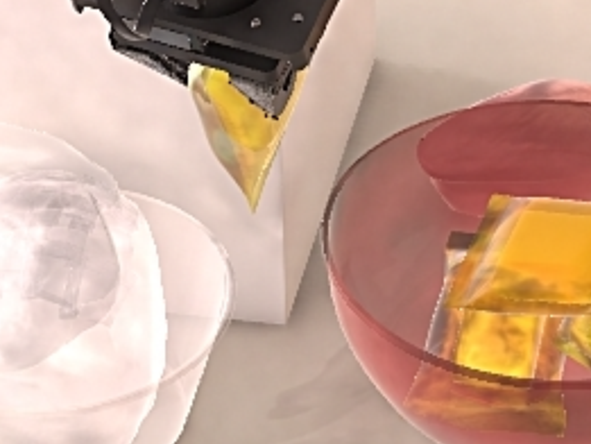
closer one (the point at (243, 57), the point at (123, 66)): the point at (243, 57)
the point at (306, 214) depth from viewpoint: 1.40 meters
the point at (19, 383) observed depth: 1.25 meters
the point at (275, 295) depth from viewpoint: 1.36 meters
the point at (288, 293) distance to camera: 1.37 meters
